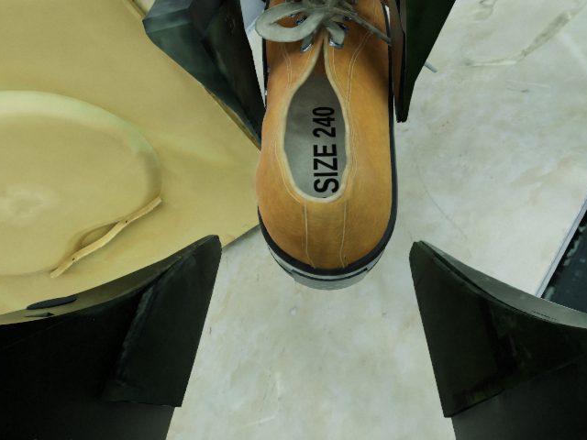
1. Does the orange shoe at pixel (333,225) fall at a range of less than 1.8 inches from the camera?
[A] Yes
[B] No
[B] No
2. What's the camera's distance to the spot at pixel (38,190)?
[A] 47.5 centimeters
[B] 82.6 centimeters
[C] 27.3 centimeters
[C] 27.3 centimeters
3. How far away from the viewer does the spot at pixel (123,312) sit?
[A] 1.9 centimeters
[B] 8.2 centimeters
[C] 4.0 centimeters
[B] 8.2 centimeters
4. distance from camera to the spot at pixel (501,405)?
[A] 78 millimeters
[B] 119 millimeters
[A] 78 millimeters
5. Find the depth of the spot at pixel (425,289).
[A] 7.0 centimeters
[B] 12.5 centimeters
[B] 12.5 centimeters
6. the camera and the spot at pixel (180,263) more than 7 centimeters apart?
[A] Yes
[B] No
[A] Yes
